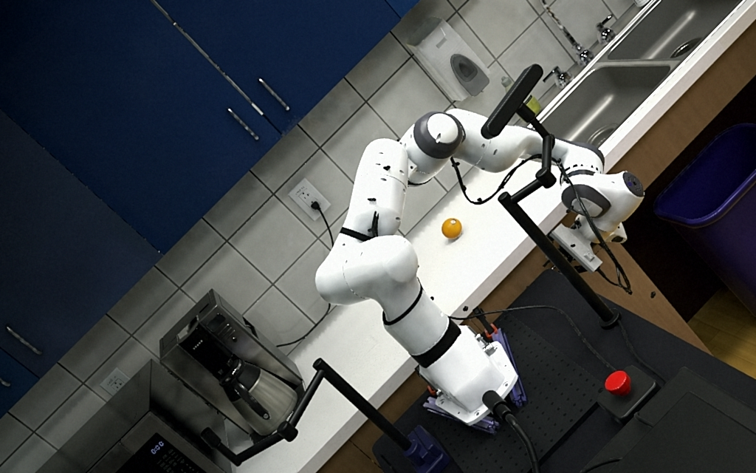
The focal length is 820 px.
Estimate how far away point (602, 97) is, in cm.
261.7
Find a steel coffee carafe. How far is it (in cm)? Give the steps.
Pixel: (258, 396)
Endpoints: (239, 413), (275, 377)
Size in the image = √((275 − 239)² + (413 − 377)²) = 51 px
True size ≈ 13.6 cm
Distance = focal length × true size / size in the image = 820 × 13.6 / 51 = 218.7 cm
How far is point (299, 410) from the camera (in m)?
1.543
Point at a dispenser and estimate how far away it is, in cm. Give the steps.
Pixel: (461, 68)
Endpoints: (451, 55), (483, 91)
Size in the image = √((483 − 451)² + (91 − 55)²) = 48 px
True size ≈ 14.7 cm
Distance = focal length × true size / size in the image = 820 × 14.7 / 48 = 251.1 cm
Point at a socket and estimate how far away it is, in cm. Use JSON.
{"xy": [306, 191], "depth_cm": 254.5}
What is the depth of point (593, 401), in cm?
148.2
